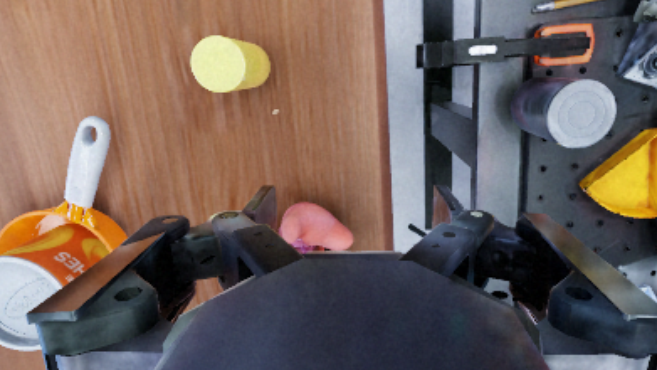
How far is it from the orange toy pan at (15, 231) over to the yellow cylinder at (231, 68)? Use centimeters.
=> 21.2
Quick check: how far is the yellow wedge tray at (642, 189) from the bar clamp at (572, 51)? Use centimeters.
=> 13.0
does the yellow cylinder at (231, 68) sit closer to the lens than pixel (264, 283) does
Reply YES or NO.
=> NO.
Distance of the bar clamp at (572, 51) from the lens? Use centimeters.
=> 27.3
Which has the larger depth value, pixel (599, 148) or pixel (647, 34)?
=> pixel (599, 148)
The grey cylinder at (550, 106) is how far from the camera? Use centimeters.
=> 23.4
